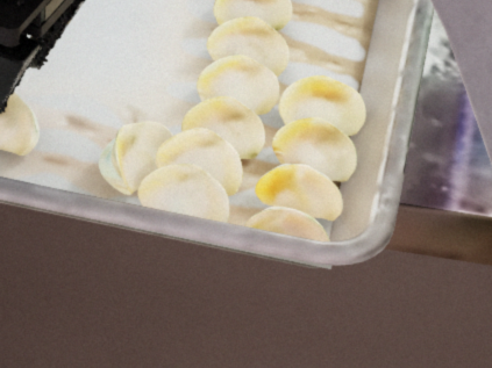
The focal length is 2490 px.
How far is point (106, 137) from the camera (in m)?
1.467
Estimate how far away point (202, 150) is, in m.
1.443
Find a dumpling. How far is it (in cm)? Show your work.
Pixel: (270, 190)
Opposite edges: (260, 178), (341, 199)
Size in the image = √((341 - 260)² + (199 - 178)²) = 84 px
True size ≈ 4.8 cm
Depth = focal length × true size / size in the image = 2490 × 4.8 / 84 = 142.3 cm
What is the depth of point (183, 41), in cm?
153.4
